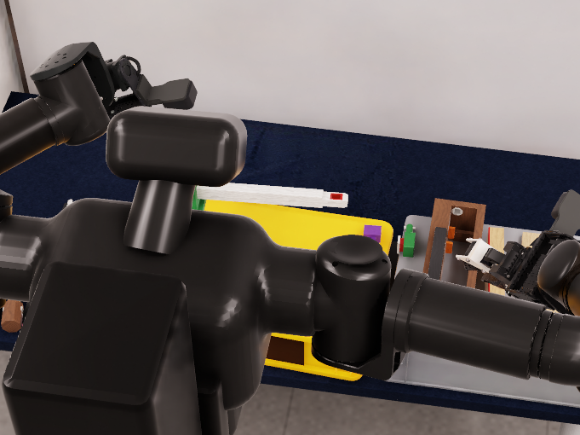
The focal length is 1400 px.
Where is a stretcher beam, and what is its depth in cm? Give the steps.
Position in the image: (301, 200)
Endpoints: (196, 189), (348, 200)
Size in the image = sqrt((348 - 196)**2 + (200 - 189)**2) = 152 px
Physical size ~ 24.5 cm
Distance = focal length * physical size / size in the image = 1400 * 24.5 / 152 = 225.7 cm
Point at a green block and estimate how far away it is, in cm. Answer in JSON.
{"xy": [402, 245], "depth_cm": 240.1}
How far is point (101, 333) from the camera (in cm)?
136.4
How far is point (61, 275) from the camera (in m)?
1.412
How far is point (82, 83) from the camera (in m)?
2.005
